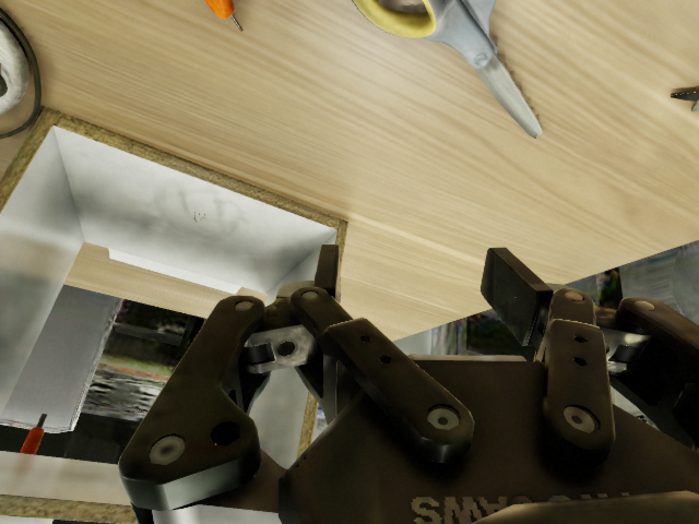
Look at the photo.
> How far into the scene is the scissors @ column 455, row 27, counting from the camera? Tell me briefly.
Depth: 23.8cm.
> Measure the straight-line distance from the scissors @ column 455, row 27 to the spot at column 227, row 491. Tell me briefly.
Roughly 25.7cm.
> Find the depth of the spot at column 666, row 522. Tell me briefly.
Close to 4.0cm.
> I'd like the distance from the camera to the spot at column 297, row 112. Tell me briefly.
33.5cm or so.
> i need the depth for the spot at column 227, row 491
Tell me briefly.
Roughly 7.4cm.
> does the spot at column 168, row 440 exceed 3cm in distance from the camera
yes
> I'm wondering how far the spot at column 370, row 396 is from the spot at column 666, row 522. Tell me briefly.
It comes to 5.3cm.
